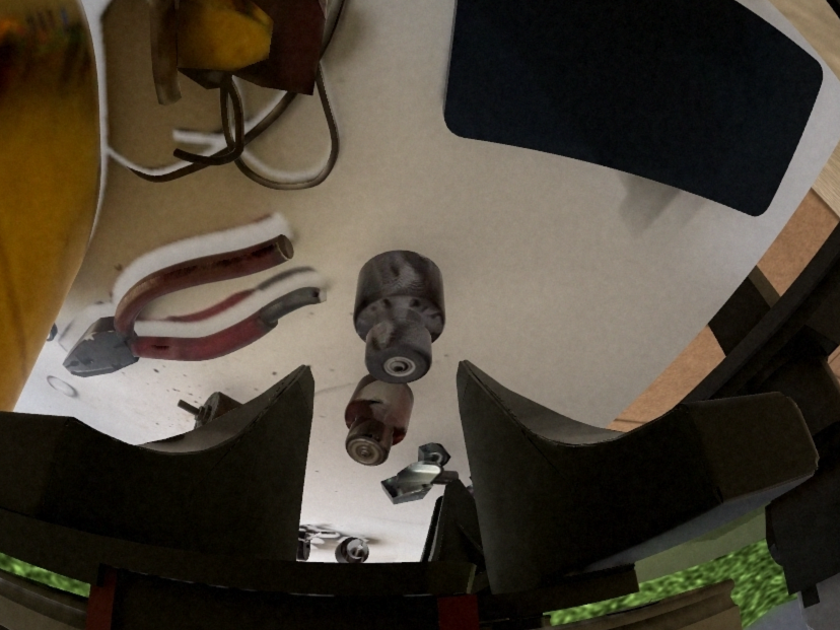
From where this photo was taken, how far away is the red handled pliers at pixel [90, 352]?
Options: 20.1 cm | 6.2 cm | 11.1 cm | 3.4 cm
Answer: 20.1 cm
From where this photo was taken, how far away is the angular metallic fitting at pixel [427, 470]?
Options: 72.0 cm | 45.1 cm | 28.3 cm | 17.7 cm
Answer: 28.3 cm
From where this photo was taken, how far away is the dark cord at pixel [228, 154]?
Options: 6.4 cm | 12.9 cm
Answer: 12.9 cm
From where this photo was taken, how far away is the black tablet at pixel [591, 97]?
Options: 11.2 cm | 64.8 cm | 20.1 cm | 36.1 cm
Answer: 11.2 cm
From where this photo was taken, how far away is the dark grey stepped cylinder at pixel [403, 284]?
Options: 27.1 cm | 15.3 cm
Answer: 15.3 cm
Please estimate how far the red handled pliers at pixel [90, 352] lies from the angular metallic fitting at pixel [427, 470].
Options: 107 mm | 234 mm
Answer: 234 mm
